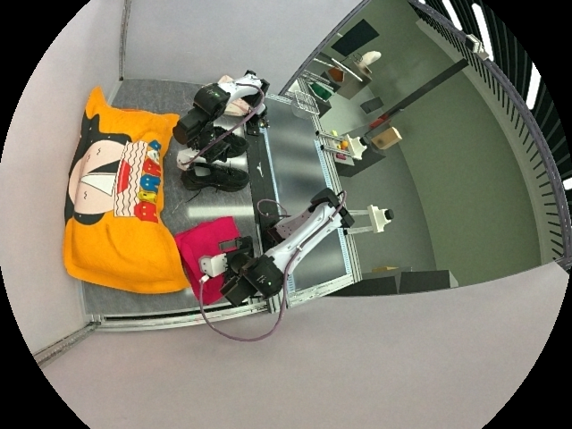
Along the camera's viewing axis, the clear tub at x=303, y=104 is 1.26m out.
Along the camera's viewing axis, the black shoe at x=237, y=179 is 0.76m out.
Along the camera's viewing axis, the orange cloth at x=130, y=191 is 0.47m out.
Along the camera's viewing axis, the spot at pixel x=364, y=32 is 0.75m out.
